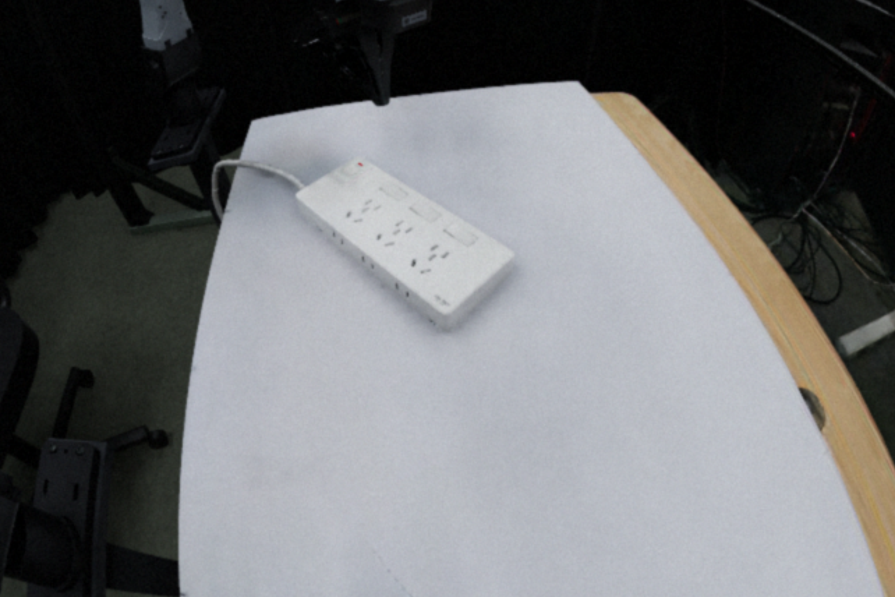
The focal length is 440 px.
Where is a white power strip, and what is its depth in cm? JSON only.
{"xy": [382, 242], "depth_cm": 38.0}
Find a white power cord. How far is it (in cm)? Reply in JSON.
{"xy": [297, 183], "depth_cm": 45.6}
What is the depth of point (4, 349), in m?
0.501
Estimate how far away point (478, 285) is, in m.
0.345
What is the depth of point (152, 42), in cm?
46.6
